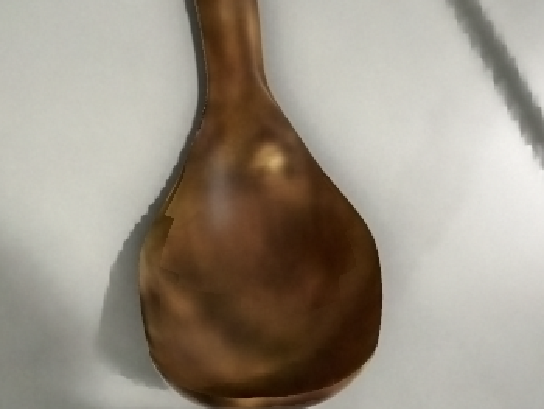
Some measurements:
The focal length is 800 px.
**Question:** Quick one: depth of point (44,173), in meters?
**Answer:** ~0.290 m

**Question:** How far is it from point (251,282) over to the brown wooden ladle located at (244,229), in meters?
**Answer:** ~0.019 m

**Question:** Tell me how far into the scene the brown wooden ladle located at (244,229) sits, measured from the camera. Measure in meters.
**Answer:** ~0.283 m

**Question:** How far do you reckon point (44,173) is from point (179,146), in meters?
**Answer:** ~0.051 m

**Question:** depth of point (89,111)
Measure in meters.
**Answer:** ~0.289 m

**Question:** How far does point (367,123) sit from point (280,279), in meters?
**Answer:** ~0.064 m

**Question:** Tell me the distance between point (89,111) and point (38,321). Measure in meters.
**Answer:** ~0.080 m

